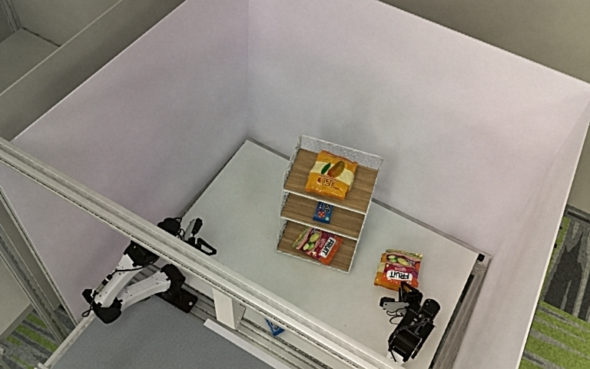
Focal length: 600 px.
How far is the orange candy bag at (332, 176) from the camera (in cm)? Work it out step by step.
Actual size ≈ 14.7 cm
Edges: (311, 169), (352, 183)
Size in the image = √((352 - 311)² + (183 - 169)²) = 43 px
Distance from the camera = focal length · actual size / size in the image = 600 · 14.7 / 43 = 205.1 cm
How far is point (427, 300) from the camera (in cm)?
203.1
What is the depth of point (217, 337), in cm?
212.4
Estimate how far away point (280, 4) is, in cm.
206.1
